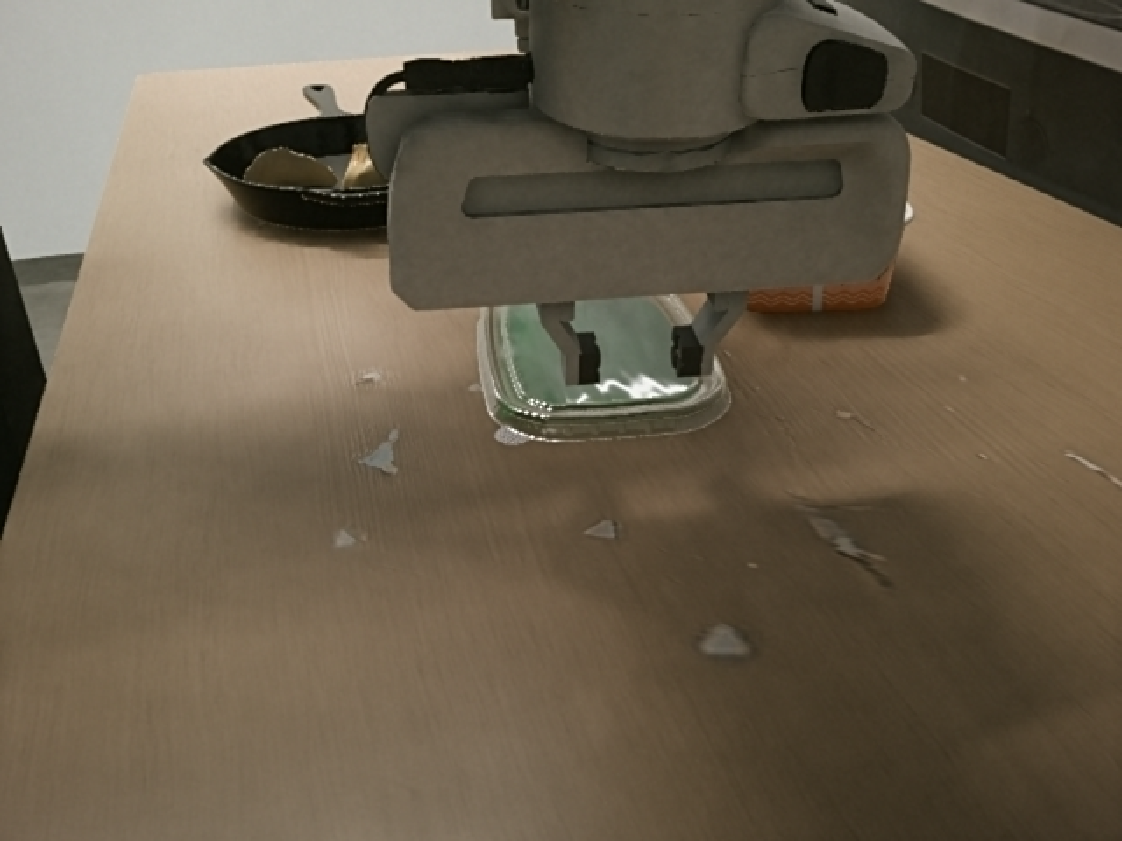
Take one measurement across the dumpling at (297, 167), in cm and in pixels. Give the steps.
True size ≈ 5.9 cm
Opposite edges: (248, 167), (327, 167)
Size in the image = 327 − 248 = 79 px
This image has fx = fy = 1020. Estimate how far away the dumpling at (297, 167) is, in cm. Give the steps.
Depth = focal length × true size / size in the image = 1020 × 5.9 / 79 = 76.2 cm
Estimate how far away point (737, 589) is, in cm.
38.4
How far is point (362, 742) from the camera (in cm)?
32.2
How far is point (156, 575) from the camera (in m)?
0.395
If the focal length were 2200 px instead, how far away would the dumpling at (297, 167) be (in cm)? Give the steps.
Depth = focal length × true size / size in the image = 2200 × 5.9 / 79 = 164.3 cm
